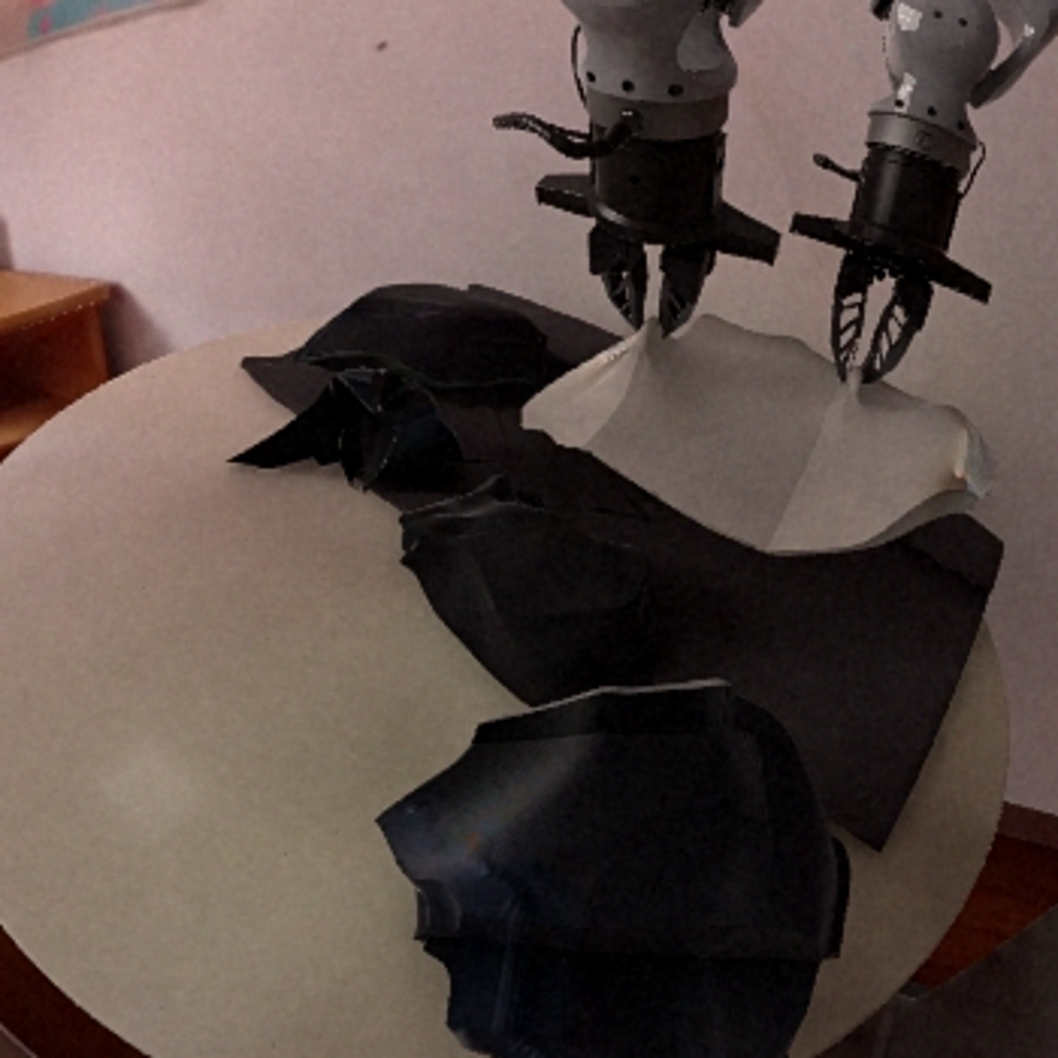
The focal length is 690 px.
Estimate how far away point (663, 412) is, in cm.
43.0
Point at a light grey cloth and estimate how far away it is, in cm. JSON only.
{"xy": [714, 436], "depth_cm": 42.2}
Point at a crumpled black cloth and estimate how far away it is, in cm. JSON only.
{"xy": [406, 439], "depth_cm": 46.5}
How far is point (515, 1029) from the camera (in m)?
0.17
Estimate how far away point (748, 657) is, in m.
0.38
